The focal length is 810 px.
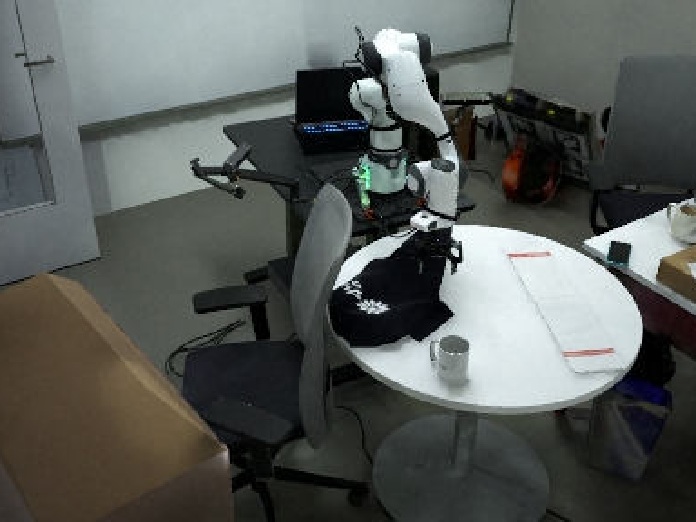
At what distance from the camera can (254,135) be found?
132.96 inches

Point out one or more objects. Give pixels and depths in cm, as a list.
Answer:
- office chair (249, 408): 214.1 cm
- desk chair (666, 93): 344.2 cm
- tall cardboard box (91, 450): 110.3 cm
- white mug (454, 354): 202.5 cm

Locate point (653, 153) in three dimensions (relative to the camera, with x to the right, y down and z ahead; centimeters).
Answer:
(133.7, -47.2, 354.0)

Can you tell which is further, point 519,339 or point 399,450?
point 399,450

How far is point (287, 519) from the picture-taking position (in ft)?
8.63

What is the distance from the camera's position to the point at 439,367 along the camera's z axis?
6.793ft

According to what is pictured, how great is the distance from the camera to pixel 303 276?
2442 millimetres

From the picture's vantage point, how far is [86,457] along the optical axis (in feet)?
3.60

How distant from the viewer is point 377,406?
3087 millimetres

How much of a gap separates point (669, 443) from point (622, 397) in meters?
0.49

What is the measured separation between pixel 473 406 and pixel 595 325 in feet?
1.65

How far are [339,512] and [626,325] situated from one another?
1098 mm

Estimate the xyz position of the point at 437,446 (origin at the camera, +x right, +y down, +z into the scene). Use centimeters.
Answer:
(31.7, 65.5, 286.1)

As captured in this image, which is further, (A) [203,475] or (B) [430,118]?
(B) [430,118]

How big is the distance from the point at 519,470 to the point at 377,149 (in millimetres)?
1204

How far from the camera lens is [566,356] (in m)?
2.17

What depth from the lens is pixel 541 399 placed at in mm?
2030
